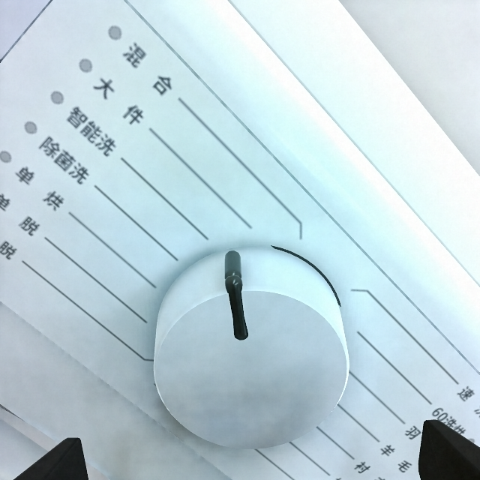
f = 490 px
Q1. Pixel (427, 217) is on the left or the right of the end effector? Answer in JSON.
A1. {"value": "right"}

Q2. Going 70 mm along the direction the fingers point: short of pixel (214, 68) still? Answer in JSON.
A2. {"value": false}

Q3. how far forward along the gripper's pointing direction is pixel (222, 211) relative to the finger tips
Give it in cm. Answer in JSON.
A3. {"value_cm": 4.4}

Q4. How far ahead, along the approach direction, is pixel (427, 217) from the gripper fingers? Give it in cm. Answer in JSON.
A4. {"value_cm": 8.1}

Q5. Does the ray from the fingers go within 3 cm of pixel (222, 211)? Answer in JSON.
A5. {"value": false}

